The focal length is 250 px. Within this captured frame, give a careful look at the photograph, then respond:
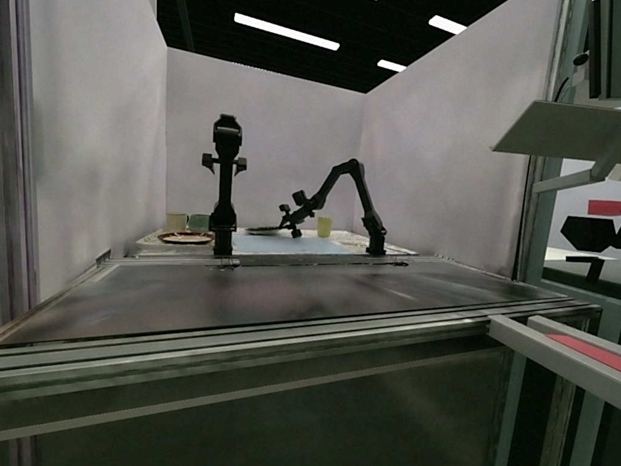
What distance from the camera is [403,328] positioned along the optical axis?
1.503 feet

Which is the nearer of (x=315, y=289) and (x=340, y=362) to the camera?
(x=340, y=362)

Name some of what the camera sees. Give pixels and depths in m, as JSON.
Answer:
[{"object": "light blue cloth", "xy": [308, 243], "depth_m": 1.185}, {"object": "red rimmed plate", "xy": [189, 239], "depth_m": 0.999}]

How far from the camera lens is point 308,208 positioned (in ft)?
3.942

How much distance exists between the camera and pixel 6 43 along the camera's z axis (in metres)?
0.364

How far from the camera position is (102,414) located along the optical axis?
315 mm

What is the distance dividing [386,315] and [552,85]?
890 mm

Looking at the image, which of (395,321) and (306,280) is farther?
(306,280)

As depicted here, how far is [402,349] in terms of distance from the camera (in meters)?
0.518

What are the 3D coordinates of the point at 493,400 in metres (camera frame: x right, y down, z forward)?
(0.649, 0.595, 0.931)

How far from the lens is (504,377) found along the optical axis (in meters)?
0.899

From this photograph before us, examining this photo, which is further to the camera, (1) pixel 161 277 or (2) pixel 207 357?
(1) pixel 161 277

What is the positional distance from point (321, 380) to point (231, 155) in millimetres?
632

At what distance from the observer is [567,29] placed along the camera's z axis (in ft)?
2.500

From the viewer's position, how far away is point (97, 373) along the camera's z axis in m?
0.302

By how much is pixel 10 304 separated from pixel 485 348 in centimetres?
89.8

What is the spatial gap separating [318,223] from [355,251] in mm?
378

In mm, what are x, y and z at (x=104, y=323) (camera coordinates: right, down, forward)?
(-316, 138, 381)
